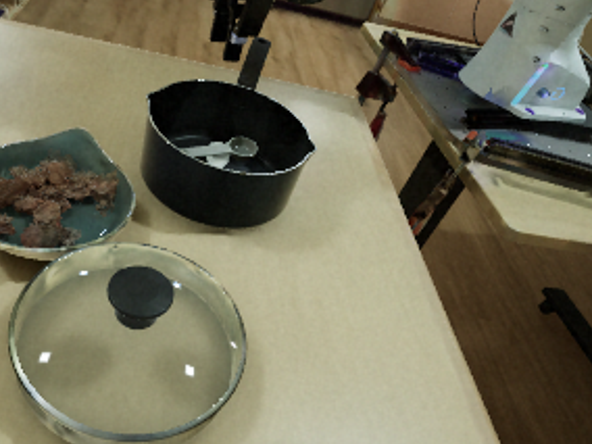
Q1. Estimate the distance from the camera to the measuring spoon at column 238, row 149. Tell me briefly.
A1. Close to 0.742 m.

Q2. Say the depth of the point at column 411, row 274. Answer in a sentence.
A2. It's about 0.673 m away.

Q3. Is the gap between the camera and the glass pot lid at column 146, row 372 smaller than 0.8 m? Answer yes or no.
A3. Yes

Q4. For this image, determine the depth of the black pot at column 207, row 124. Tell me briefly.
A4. Approximately 0.733 m.

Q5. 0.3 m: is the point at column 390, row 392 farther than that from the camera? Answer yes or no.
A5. Yes

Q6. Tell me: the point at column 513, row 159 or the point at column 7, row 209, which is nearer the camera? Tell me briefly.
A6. The point at column 7, row 209, it seems.

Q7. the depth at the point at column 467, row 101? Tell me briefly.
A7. 0.997 m.

